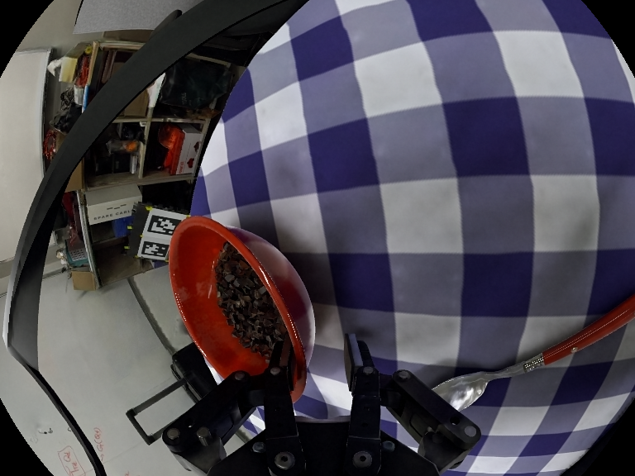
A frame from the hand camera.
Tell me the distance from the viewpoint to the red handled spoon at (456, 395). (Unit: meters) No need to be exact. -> 0.13
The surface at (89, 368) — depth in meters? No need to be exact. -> 0.77
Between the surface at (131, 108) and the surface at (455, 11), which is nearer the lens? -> surface at (455, 11)
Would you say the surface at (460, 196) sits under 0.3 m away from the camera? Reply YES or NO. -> YES
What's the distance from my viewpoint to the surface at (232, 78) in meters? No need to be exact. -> 1.13
